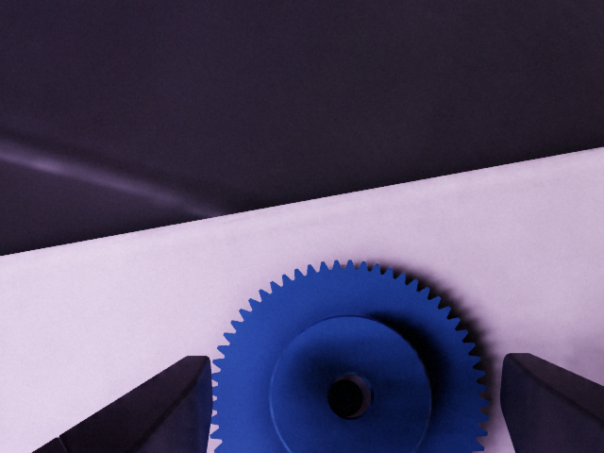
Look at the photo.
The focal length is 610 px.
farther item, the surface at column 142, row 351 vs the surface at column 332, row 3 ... surface at column 332, row 3
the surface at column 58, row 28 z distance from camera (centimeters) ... 18.3
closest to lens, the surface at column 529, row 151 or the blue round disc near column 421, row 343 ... blue round disc near column 421, row 343
